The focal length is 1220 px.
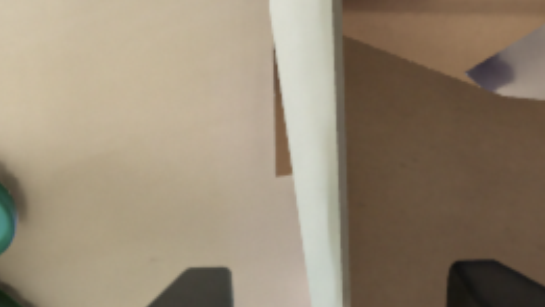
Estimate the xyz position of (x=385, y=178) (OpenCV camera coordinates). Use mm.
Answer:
(19, 4, 200)

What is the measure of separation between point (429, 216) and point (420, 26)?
0.213ft

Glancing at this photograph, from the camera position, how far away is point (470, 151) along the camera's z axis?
0.691 feet

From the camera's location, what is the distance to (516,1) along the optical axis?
250mm

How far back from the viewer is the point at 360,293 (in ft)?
0.583

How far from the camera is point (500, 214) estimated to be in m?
0.198

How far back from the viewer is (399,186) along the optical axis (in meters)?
0.199

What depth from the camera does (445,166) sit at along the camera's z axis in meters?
0.206

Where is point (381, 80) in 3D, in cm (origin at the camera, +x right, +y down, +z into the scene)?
(2.0, -1.3, 22.4)

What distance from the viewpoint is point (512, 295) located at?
97mm

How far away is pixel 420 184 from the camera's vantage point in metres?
0.201

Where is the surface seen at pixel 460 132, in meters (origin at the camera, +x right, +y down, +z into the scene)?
(0.033, -0.004, 0.215)

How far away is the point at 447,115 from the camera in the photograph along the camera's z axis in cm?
21.8
